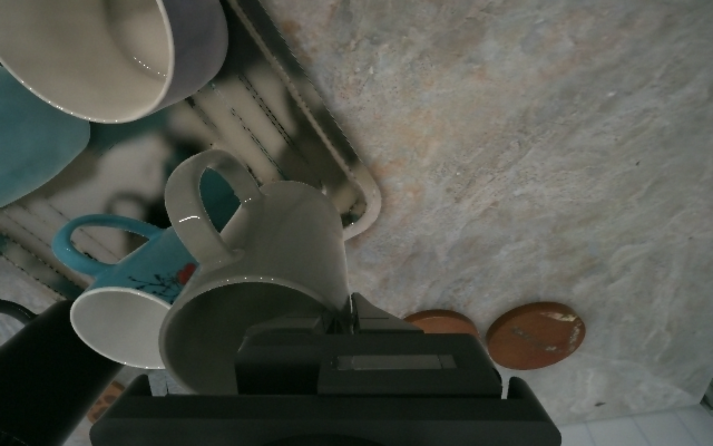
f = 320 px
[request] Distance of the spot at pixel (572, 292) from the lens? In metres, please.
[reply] The camera is 0.346 m from the spot at pixel (572, 292).
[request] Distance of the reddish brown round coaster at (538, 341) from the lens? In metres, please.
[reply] The camera is 0.370 m from the reddish brown round coaster at (538, 341).
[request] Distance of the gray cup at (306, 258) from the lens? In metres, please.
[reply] The camera is 0.137 m from the gray cup at (306, 258).
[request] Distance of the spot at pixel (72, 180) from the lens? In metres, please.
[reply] The camera is 0.271 m from the spot at pixel (72, 180).
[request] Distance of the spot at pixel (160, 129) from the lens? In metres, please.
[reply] The camera is 0.248 m from the spot at pixel (160, 129).
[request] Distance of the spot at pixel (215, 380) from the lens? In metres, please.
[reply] The camera is 0.152 m from the spot at pixel (215, 380).
